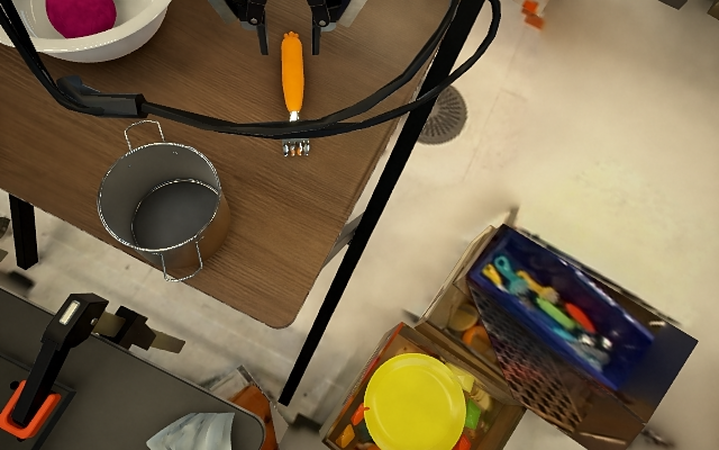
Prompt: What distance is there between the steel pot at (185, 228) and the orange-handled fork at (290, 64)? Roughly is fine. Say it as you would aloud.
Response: eight inches

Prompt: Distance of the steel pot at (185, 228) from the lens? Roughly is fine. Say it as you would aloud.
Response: seventeen inches

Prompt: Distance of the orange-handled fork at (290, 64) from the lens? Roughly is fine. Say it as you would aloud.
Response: nineteen inches

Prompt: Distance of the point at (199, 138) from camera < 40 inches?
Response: yes

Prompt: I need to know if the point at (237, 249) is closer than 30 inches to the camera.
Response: yes

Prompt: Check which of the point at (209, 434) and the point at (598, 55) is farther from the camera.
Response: the point at (598, 55)

